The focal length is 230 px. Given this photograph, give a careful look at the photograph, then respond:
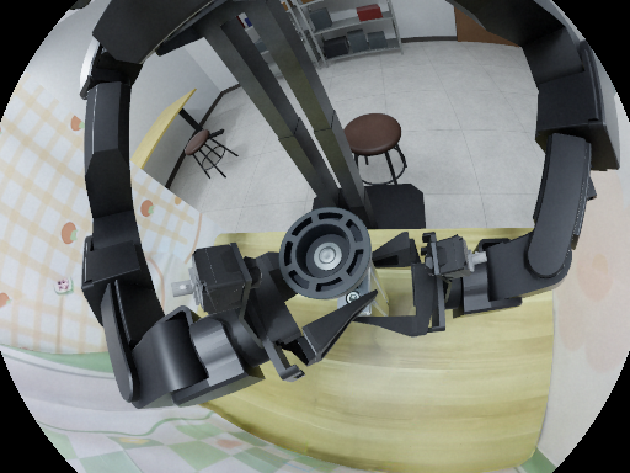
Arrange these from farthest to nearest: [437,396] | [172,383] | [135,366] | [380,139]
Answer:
1. [380,139]
2. [437,396]
3. [135,366]
4. [172,383]

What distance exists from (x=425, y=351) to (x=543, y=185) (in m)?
0.391

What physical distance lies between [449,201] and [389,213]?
0.492m

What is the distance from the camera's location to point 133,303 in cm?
20.1

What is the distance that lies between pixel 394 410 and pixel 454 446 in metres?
0.177

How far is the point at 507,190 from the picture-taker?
1.097 m

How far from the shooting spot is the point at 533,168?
41.39 inches

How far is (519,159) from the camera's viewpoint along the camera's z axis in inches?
43.98

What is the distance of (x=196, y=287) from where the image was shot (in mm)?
101

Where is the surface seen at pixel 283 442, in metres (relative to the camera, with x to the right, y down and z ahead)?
(-0.079, 0.517, 0.412)

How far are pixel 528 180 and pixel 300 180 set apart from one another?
1700 mm

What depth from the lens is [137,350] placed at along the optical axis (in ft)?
0.484

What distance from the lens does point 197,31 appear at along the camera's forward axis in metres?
0.258

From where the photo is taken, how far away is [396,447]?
0.328 m

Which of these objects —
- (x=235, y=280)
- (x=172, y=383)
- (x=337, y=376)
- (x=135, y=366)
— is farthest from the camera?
(x=337, y=376)

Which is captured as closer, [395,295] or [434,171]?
[395,295]

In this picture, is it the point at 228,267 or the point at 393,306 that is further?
the point at 393,306

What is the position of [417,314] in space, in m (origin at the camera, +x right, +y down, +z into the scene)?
(0.094, 0.072, 0.190)

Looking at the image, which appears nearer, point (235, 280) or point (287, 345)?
point (235, 280)

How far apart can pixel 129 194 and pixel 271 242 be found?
422 millimetres

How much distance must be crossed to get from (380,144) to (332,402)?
1.047m

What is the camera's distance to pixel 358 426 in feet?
1.251

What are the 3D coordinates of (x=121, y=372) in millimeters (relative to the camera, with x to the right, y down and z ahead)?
(-179, 126, 133)
